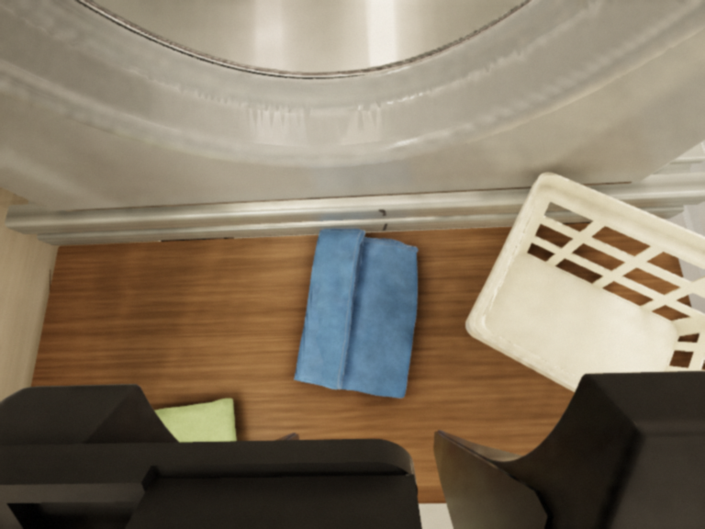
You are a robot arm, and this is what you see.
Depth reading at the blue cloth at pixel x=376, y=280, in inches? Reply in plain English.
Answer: Its depth is about 9.2 in.
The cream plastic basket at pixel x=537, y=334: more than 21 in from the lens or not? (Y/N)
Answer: N
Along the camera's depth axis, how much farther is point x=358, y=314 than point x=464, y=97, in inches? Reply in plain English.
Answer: Roughly 2.5 in.
